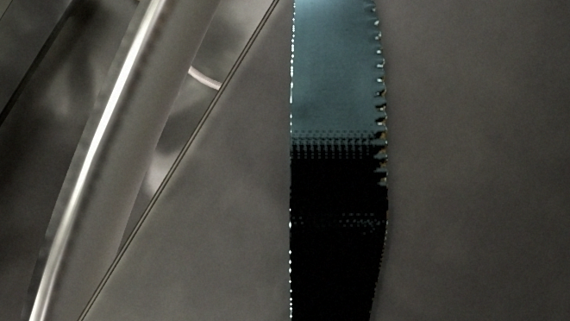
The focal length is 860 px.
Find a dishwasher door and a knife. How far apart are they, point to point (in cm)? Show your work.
Dishwasher door: at (78, 261), depth: about 24.8 cm
Knife: at (328, 26), depth: about 16.3 cm
Gap in the image plane: about 9.1 cm
Depth gap = 24.8 - 16.3 = 8.5 cm
Total distance = sqrt(gap in the image plane^2 + depth gap^2) = sqrt(9.1^2 + 8.5^2) = 12.5 cm
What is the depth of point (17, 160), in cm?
104.3
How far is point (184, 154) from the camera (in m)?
0.165
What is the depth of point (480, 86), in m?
0.163
